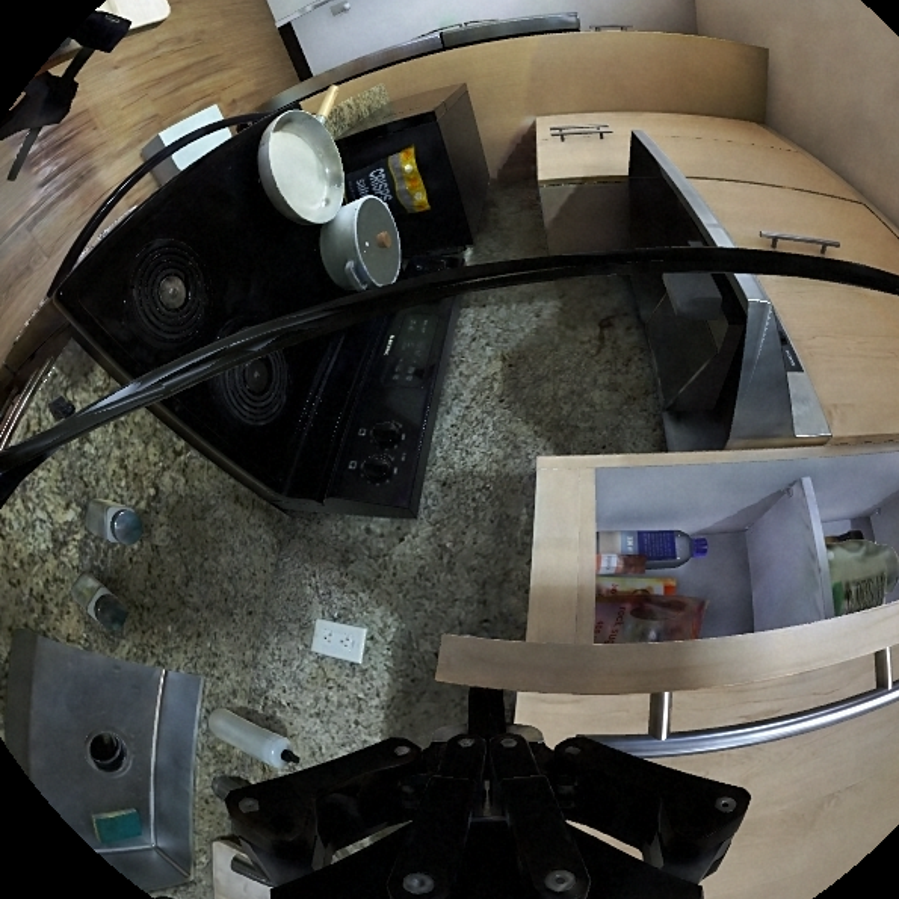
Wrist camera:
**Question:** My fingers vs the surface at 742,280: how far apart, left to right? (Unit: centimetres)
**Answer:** right by 26

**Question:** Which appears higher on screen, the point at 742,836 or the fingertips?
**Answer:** the fingertips

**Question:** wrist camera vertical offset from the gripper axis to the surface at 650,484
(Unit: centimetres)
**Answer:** up by 9

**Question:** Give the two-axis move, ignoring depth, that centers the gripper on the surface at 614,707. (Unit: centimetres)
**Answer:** right by 11; down by 11

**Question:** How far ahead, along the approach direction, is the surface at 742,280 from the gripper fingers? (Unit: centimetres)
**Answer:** 15

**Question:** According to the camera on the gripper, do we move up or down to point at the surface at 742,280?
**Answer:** up

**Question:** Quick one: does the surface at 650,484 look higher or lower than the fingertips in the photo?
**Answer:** higher

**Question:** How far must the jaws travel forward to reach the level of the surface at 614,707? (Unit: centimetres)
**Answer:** 16

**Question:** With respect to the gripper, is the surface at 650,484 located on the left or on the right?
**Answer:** right

